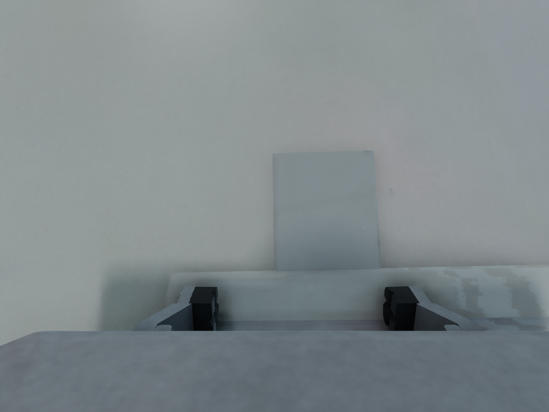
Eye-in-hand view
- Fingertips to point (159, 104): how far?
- 12.7 centimeters
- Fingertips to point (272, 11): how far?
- 15.9 centimeters
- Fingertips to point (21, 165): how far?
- 16.4 centimeters
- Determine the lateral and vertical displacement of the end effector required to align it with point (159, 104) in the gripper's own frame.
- 7.5 centimeters to the left, 8.4 centimeters up
